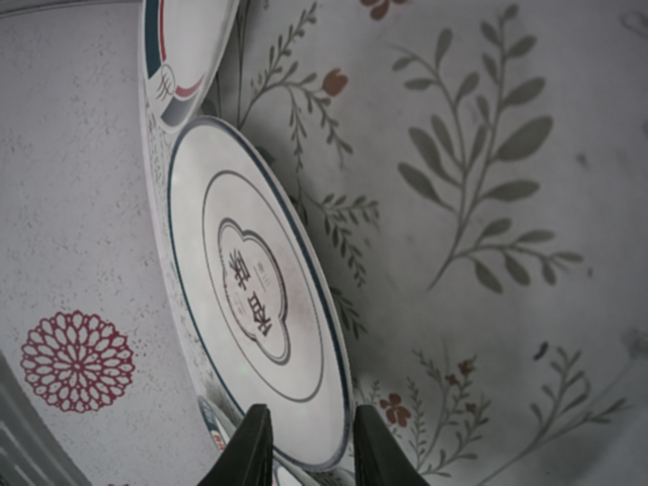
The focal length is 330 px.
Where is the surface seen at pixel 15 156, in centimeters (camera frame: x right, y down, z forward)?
(-33.9, -9.5, 24.7)

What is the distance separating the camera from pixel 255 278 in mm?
148

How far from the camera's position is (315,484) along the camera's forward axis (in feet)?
0.501

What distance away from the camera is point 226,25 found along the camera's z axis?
0.307ft

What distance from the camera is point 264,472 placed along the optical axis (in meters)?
0.079

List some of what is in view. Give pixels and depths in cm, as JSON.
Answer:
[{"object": "white plate", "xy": [257, 351], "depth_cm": 17.3}]

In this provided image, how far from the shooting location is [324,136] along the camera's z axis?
0.324 feet

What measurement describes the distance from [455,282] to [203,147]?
0.124 m

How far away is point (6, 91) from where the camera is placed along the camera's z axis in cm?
21.7

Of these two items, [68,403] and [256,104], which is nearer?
[256,104]

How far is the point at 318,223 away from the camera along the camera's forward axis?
0.112 metres

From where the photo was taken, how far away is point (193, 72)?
0.152m

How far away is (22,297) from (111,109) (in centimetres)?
25.2

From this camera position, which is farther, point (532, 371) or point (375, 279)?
point (375, 279)

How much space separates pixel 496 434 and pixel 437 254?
0.054 m

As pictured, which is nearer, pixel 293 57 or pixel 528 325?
pixel 528 325

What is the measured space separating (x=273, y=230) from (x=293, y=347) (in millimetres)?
52

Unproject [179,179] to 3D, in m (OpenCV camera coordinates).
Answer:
(-0.084, -0.037, 0.180)
